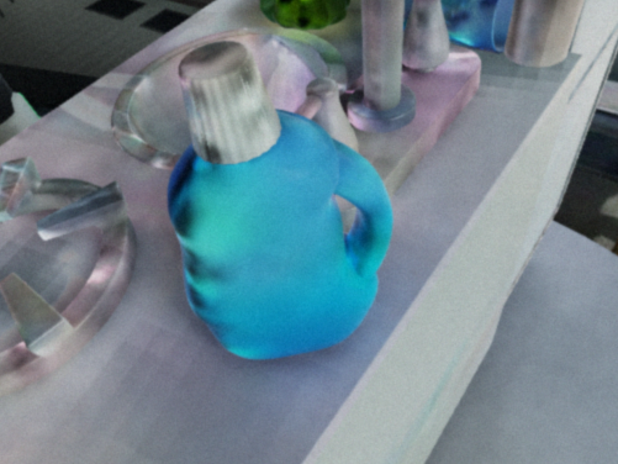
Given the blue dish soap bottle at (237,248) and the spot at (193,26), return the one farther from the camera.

the spot at (193,26)

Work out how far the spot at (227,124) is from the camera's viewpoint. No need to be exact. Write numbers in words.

twelve centimetres

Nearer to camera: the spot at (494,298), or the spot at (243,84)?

the spot at (243,84)

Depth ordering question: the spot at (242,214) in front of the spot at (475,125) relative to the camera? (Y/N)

Y

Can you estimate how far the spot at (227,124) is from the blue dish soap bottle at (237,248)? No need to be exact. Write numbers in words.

four centimetres

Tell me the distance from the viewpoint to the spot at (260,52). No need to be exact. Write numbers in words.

thirty-nine centimetres

